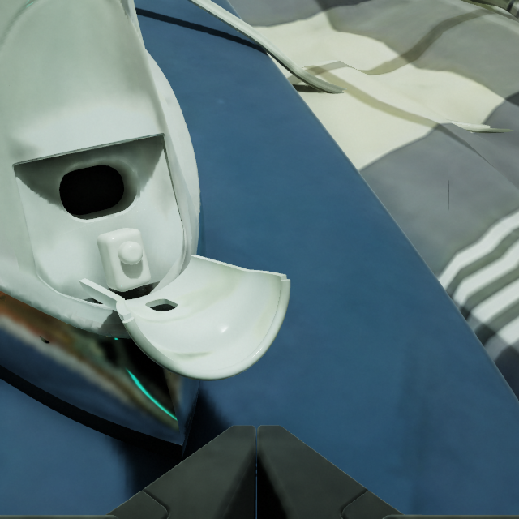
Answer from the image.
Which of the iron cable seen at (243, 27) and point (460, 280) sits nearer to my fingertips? Point (460, 280).
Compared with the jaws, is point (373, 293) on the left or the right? Right.
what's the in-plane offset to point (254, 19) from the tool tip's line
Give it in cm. Left: 0.3 centimetres, up: 14.0 centimetres.
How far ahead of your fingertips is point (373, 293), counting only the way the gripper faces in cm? 8.9 centimetres.
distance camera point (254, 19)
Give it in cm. 39.3 centimetres.
